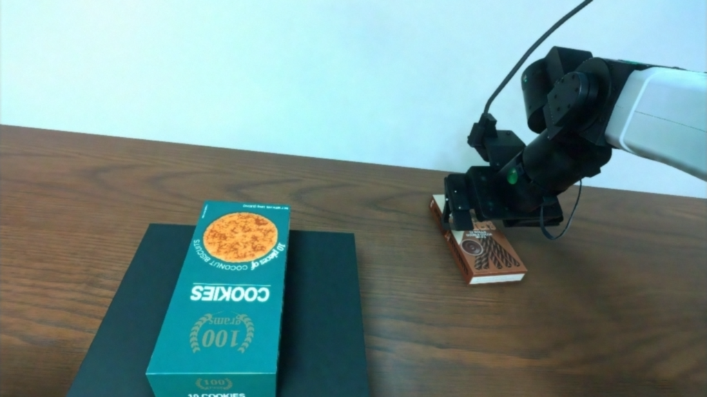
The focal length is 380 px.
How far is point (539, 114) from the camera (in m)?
0.38
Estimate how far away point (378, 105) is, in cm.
65.6
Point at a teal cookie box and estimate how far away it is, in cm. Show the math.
Pixel: (243, 323)
Endpoints: (172, 296), (283, 305)
Span in the image = √((283 − 172)² + (305 − 296)²) = 111 px
Real span ≈ 7.7 cm
Distance from the camera = focal length × real span ÷ span in the image = 380 × 7.7 ÷ 111 = 26.4 cm
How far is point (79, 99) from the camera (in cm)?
64.5
